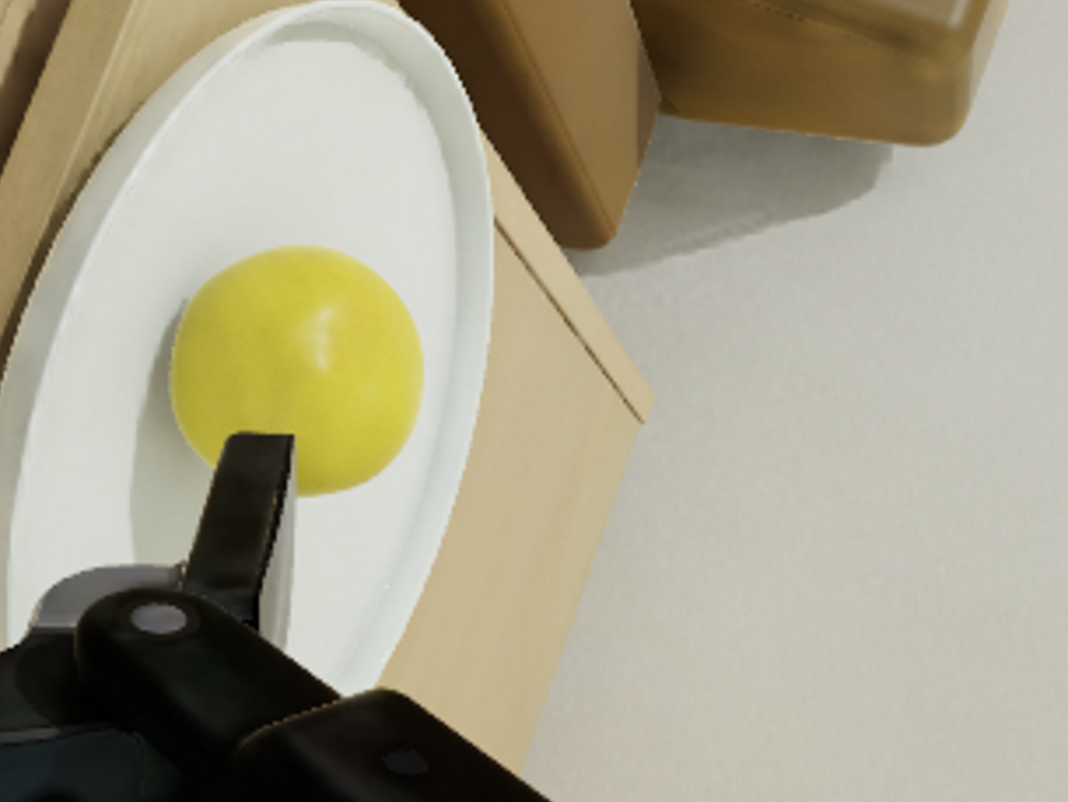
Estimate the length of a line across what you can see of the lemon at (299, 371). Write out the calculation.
Actual span ≈ 6.7 cm
Edge pixels: (171, 371), (422, 371)
Span in pixels = 422 − 171 = 251 px
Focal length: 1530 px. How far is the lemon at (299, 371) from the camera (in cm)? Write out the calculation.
Depth = focal length × actual span ÷ span in pixels = 1530 × 6.7 ÷ 251 = 40.8 cm
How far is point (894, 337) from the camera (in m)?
0.885
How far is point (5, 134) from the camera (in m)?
0.394
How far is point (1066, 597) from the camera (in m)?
0.825
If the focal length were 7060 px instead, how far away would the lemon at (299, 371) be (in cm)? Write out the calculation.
Depth = focal length × actual span ÷ span in pixels = 7060 × 6.7 ÷ 251 = 188.5 cm
